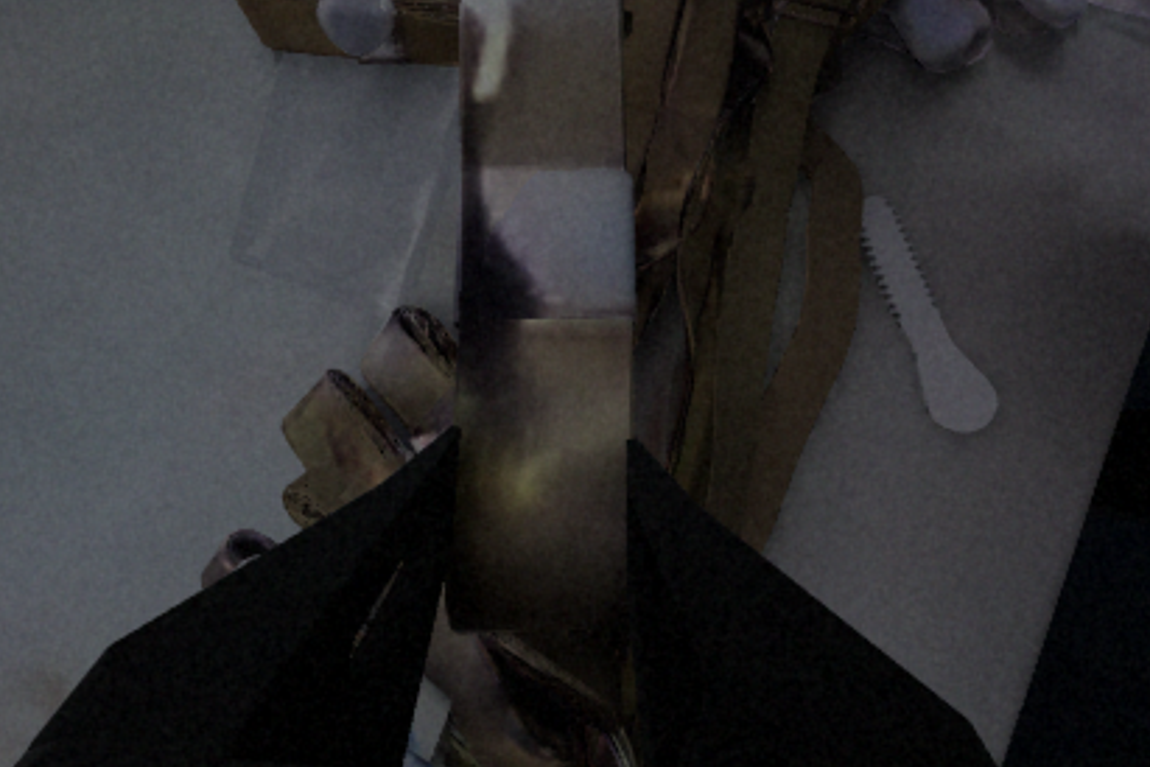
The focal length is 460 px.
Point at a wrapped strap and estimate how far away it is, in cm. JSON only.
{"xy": [521, 32], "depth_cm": 12.6}
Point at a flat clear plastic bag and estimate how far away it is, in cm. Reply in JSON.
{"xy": [300, 216], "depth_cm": 33.7}
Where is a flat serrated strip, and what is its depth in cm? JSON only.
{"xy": [907, 286], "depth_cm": 32.8}
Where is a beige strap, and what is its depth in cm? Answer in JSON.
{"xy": [742, 396], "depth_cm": 30.0}
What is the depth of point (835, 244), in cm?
32.7
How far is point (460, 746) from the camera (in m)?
0.210
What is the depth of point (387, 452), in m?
0.260
